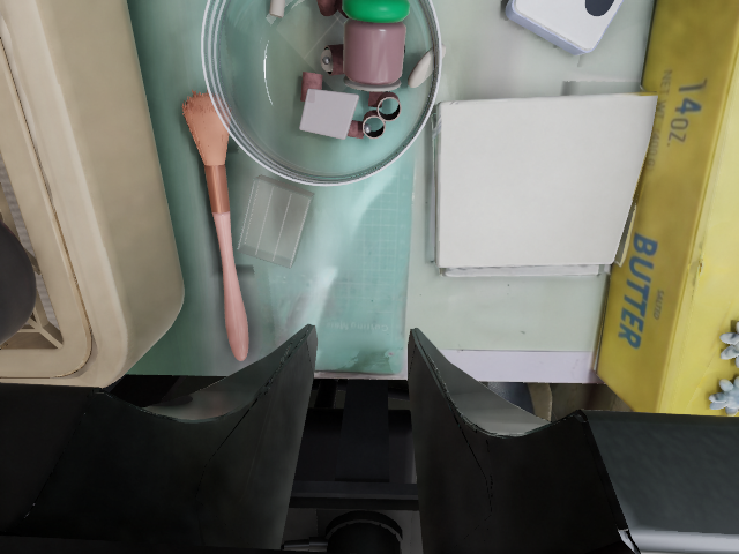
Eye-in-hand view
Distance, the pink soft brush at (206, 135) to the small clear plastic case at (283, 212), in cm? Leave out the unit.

6.3

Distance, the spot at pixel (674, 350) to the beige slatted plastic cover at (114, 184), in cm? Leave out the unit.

32.2

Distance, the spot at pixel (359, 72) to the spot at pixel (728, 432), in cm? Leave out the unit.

21.1

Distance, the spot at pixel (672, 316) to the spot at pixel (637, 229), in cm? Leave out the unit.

5.6

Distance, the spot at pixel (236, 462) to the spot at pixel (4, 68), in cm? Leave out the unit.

21.0

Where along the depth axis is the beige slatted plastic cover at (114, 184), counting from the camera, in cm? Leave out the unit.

21.8

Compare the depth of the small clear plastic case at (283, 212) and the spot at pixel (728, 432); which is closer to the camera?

spot at pixel (728, 432)

